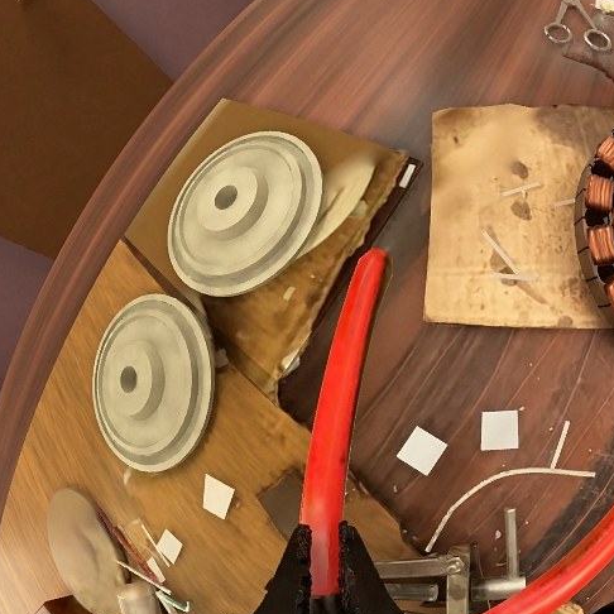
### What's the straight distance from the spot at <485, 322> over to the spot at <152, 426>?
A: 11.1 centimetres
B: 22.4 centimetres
B: 22.4 centimetres

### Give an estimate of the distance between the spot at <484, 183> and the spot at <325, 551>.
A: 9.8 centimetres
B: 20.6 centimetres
B: 20.6 centimetres

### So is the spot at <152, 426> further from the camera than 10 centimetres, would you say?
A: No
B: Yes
B: Yes

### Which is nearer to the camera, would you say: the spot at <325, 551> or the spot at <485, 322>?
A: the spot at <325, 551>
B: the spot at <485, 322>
A: the spot at <325, 551>

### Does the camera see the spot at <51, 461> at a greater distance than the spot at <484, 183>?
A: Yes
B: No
A: Yes

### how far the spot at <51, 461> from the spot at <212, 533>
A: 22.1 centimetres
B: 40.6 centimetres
A: 22.1 centimetres

